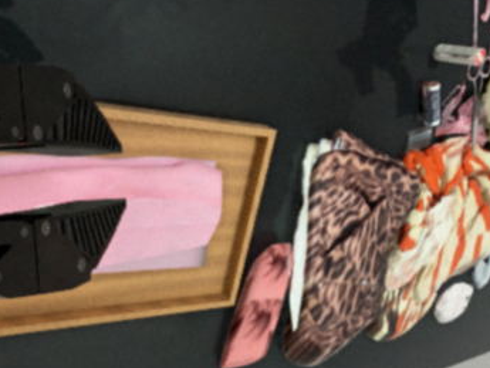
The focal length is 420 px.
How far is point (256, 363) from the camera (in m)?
0.616
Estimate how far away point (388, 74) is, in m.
0.530
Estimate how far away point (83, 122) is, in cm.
16.8
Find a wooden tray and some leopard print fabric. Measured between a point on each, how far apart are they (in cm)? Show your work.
Wooden tray: pixel (239, 249), depth ≈ 49.2 cm
Leopard print fabric: pixel (338, 272), depth ≈ 55.6 cm
Gap in the image plane ≈ 13.6 cm
Depth gap = 55.6 - 49.2 = 6.4 cm
Distance = √(gap in the image plane² + depth gap²) = √(13.6² + 6.4²) = 15.0 cm
